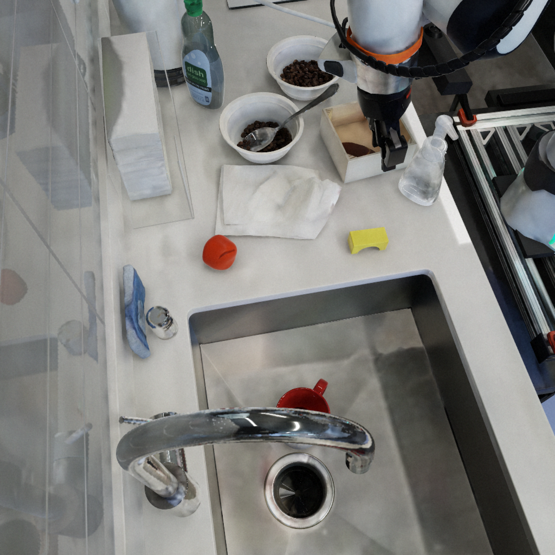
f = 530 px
Operator: I want the one farther from the camera, the white bowl located at column 239, row 117 or the faucet located at column 263, row 419.
Robot: the white bowl
Operator: Not the length, the width: how wide is the crumpled white paper towel located at column 246, row 193?
Robot: about 0.211 m
Operator: To pick up the red rounded toy located at column 220, row 258, how wide is it across?
Robot: about 0.057 m
